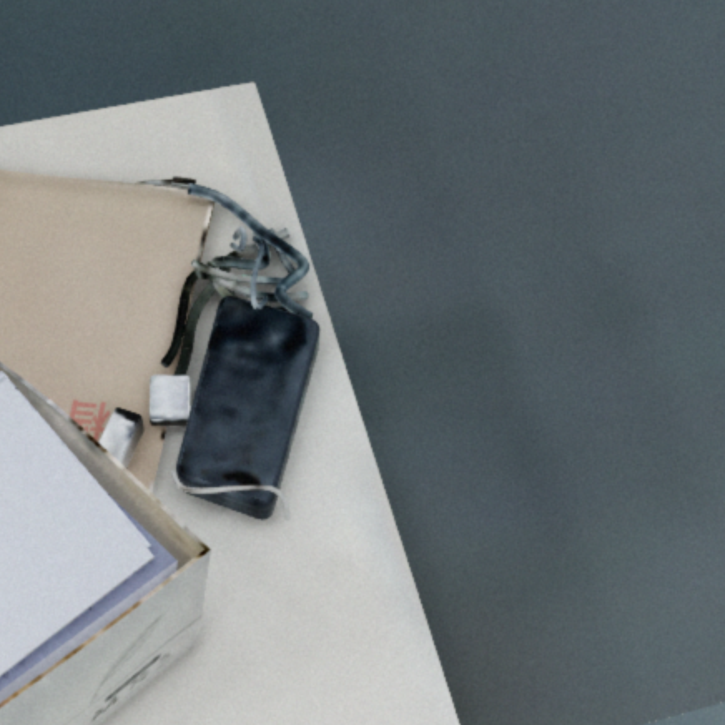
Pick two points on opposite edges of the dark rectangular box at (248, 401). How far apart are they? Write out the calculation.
Physical size ~ 10.5 cm
Edge pixels: (196, 387), (300, 415)
Size in pixels = sqrt((300 - 196)**2 + (415 - 387)**2) = 108 px
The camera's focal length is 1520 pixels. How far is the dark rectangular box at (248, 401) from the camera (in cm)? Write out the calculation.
Distance = focal length * physical size / size in pixels = 1520 * 10.5 / 108 = 147.8 cm
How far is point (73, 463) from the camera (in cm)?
124.1
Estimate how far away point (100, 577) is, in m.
1.220
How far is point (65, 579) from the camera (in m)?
1.213
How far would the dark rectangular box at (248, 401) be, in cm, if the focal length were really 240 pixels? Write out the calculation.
Distance = focal length * physical size / size in pixels = 240 * 10.5 / 108 = 23.3 cm
